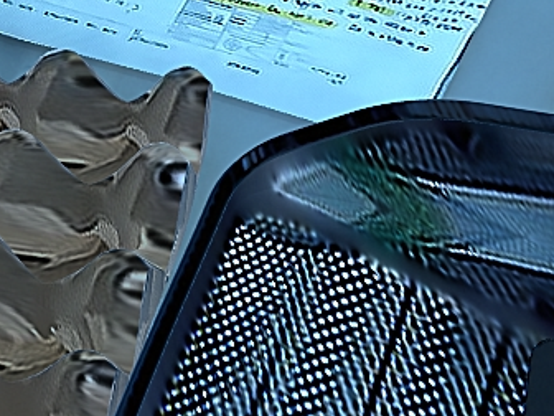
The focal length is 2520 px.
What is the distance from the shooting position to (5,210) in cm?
99.2

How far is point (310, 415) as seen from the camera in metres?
0.749

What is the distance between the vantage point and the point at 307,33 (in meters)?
1.107

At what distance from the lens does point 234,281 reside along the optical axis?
0.787 meters

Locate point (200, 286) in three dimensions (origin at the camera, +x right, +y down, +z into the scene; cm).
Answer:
(-2.4, 2.4, 78.4)

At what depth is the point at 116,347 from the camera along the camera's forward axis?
94.7cm

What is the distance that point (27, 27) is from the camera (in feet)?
3.622

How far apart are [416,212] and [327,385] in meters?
0.079

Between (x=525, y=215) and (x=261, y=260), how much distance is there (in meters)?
0.085

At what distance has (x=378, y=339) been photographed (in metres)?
0.772

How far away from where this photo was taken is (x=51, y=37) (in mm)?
1100

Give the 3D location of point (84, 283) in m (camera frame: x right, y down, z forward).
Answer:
(-0.073, 0.028, 0.951)

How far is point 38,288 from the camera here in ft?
3.170

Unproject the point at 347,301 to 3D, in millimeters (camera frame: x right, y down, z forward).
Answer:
(22, 29, 782)
